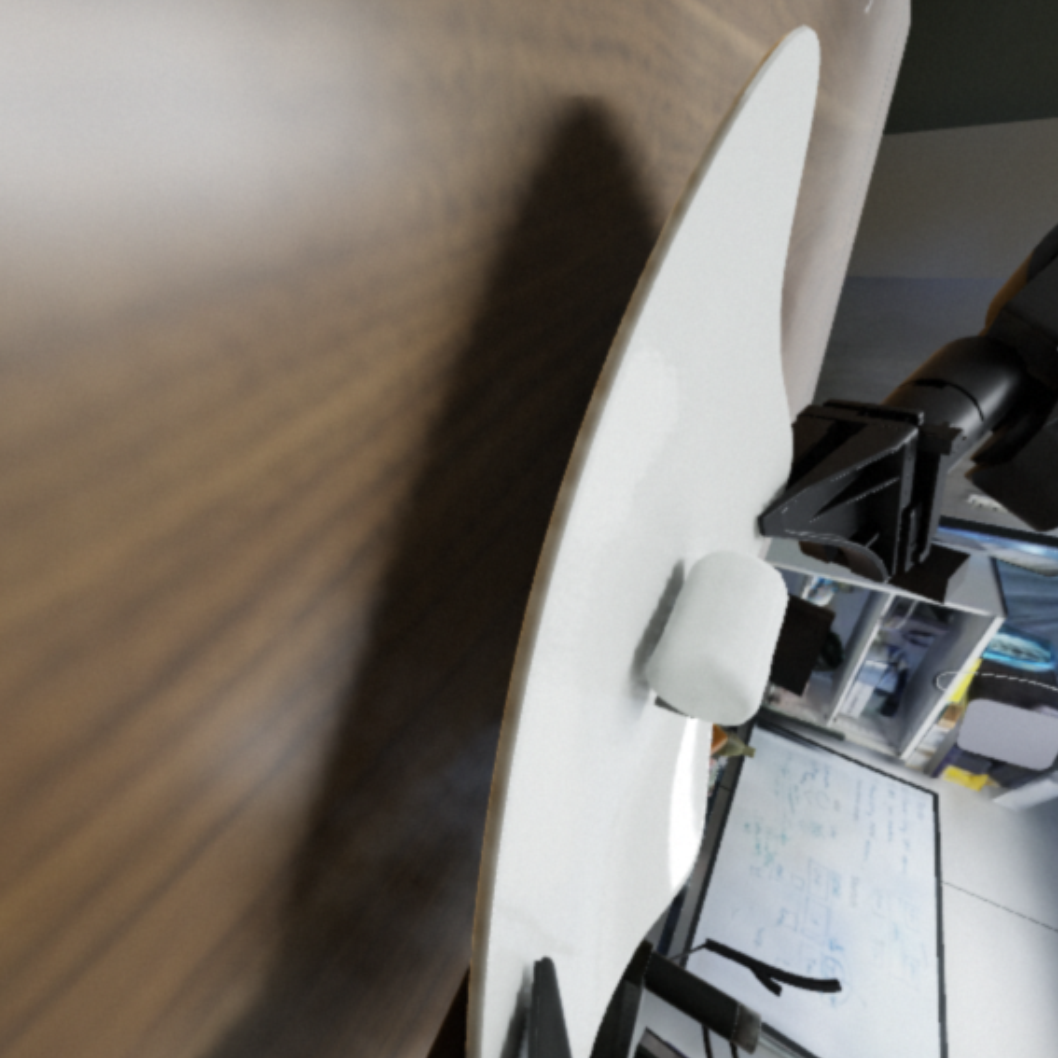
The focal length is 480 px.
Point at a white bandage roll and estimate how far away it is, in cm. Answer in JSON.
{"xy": [730, 670], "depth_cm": 12.7}
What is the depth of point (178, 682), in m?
0.047
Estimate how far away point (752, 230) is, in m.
0.097
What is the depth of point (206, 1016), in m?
0.060
